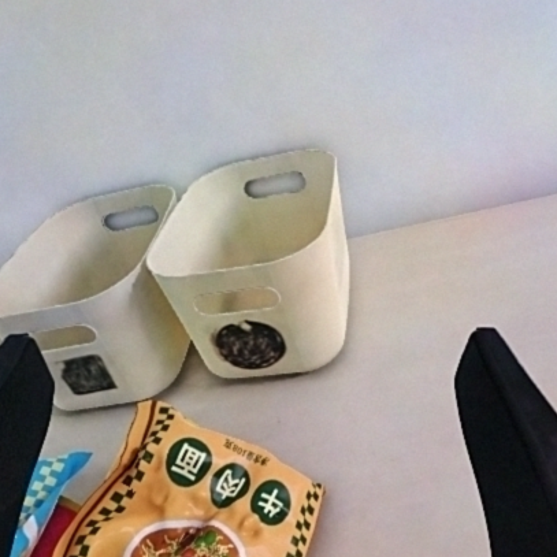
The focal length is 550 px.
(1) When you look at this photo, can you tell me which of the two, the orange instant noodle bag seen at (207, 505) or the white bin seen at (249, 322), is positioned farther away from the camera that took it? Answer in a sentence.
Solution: The white bin lies farther out.
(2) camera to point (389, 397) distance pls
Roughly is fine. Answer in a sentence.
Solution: Point (389, 397) sits about 50 cm away.
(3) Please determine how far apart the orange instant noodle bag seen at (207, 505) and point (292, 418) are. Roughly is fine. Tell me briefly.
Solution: Approximately 15 cm.
